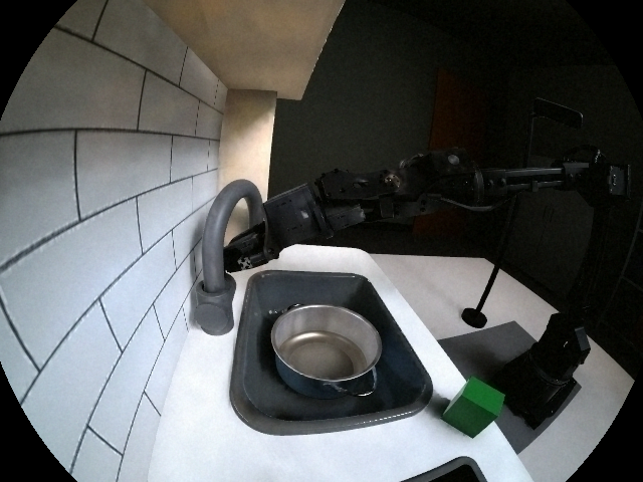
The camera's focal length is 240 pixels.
Operator: Give the 3D distance separating pixel (252, 224) and the green block located at (463, 406).
Robot: about 11.5 inches
Operator: Compute the depth of the tap spout located at (224, 207) in camera coordinates.
Robot: about 7.5 inches
Operator: Depth to the green block located at (463, 406), please.
Robot: about 4.9 inches
Operator: How far does the camera sit from the pot located at (304, 346)?
Robot: about 11.3 inches
Operator: Roughly how far is the pot located at (304, 346) from the tap spout located at (224, 207) in the actual scene?
Robot: about 8.0 inches
Operator: Tell me how far it is between pixel (385, 301) and pixel (187, 203).
Robot: about 10.6 inches
Operator: What's the distance to pixel (194, 269) from the camera position?
Robot: about 8.9 inches
